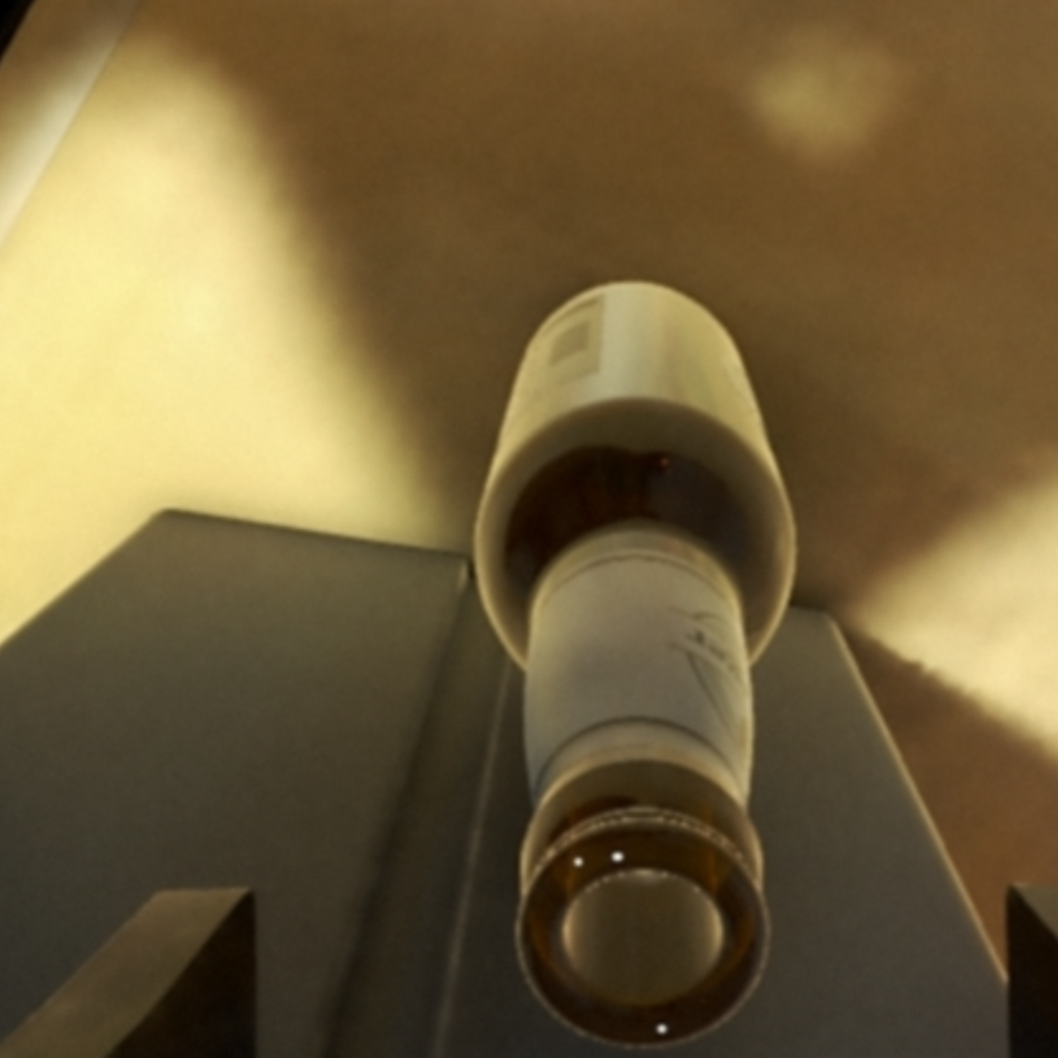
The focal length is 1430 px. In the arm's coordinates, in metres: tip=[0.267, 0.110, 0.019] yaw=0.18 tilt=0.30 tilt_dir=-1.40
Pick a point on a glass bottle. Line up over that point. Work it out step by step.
Glass bottle: at (588, 515)
Where the gripper would land: (626, 587)
Offset right in the picture ≈ -0.006 m
Offset up in the picture ≈ 0.000 m
Picture right, in the arm's axes = (cos(yaw), sin(yaw)) = (cos(0.18), sin(0.18)) = (0.984, 0.179)
Picture up, in the arm's axes = (-sin(yaw), cos(yaw)) = (-0.179, 0.984)
Move = offset right × picture right + offset up × picture up = -0.006 × (0.984, 0.179) + 0.000 × (-0.179, 0.984) = (-0.006, -0.001) m
Goal = tip + move = (0.267, 0.110) + (-0.006, -0.001) = (0.261, 0.109) m
Distance to move = √((-0.006)² + (-0.001)²) = 0.006 m
Already lined up (within 0.02 m)? 0.006 < 0.02, so yes
